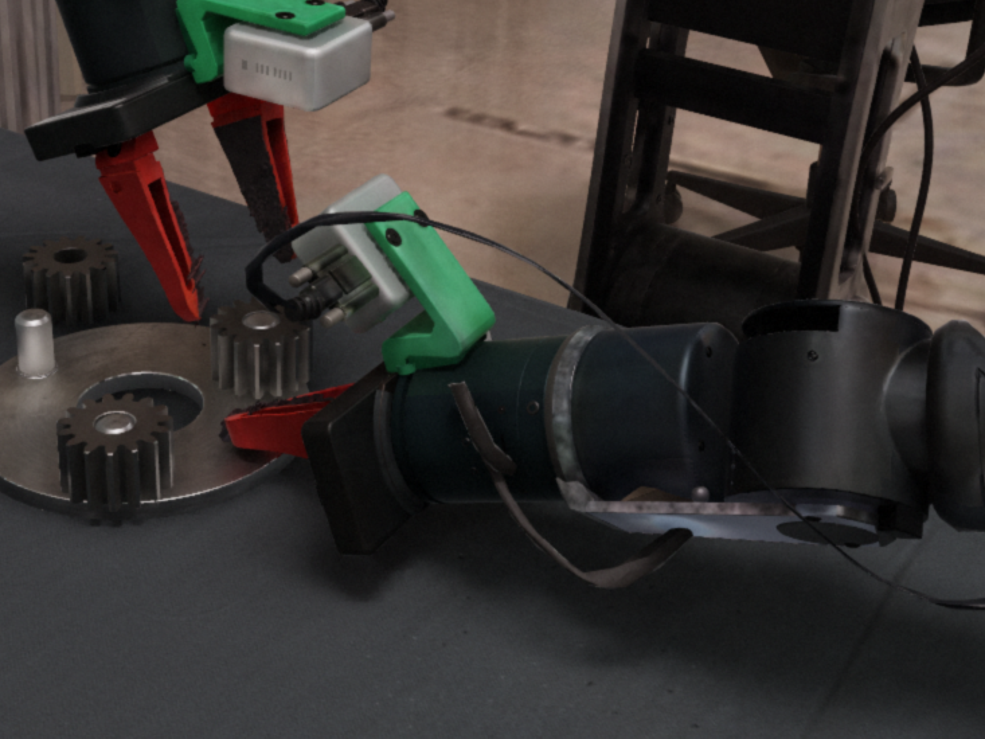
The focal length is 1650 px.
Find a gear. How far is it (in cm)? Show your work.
Position in the image: (268, 355)
Opposite edges: (210, 348), (312, 348)
Apparent size = 312 − 210 = 102 px
Physical size ≈ 4.2 cm
Distance from the camera = focal length × physical size / apparent size = 1650 × 4.2 / 102 = 67.9 cm
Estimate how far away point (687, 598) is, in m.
0.582
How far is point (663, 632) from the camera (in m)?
0.564
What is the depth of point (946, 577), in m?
0.600
